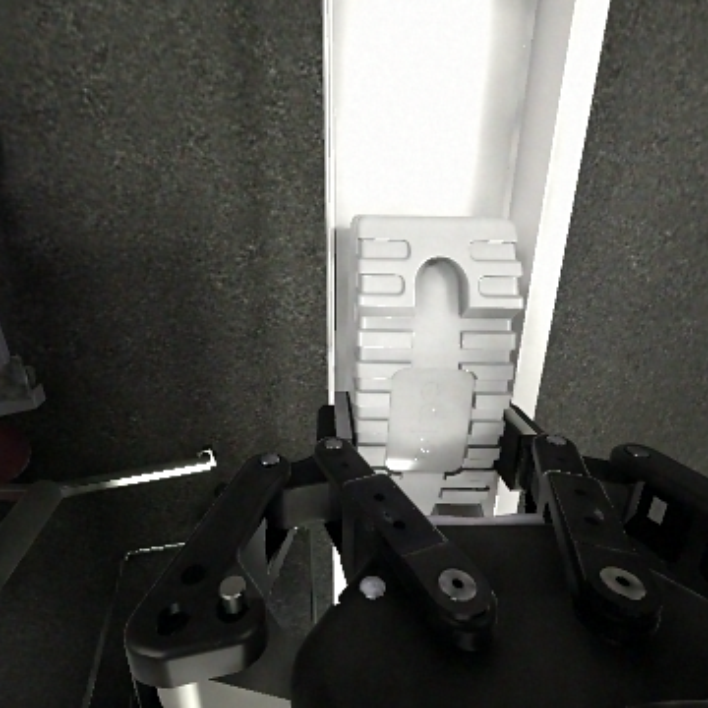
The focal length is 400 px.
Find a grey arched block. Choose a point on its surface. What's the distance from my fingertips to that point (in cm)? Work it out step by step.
Where the fingertips would meet: at (412, 411), depth: about 16.8 cm
Grey arched block: at (435, 362), depth: about 13.4 cm
Ahead = object depth - fingertip depth = 13.4 - 16.8 = -3.4 cm
Right of the fingertips: about 0.1 cm
Down from the fingertips: about -2.1 cm
Total distance = sqrt(ahead^2 + right^2 + down^2) = sqrt((-3.4)^2 + 0.1^2 + (-2.1)^2) = 4.0 cm
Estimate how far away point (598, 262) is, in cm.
96.7
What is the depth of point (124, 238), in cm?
78.2
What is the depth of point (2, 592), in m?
1.003
